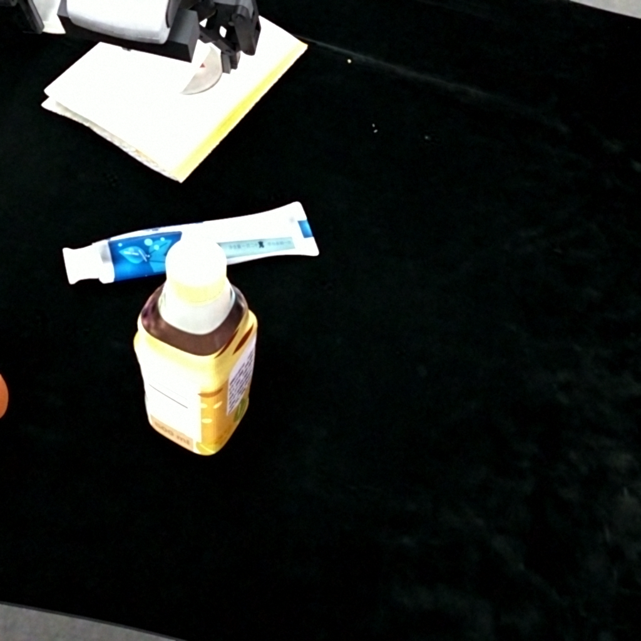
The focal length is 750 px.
Does the gap between the lens and the spot at pixel (248, 477) exceed 200 millimeters?
yes
Does the gap between the lens and the spot at pixel (240, 205) exceed 290 millimeters?
yes
Does the gap between the lens and the yellow drink bottle located at (203, 396) exceed 1000 millimeters?
no
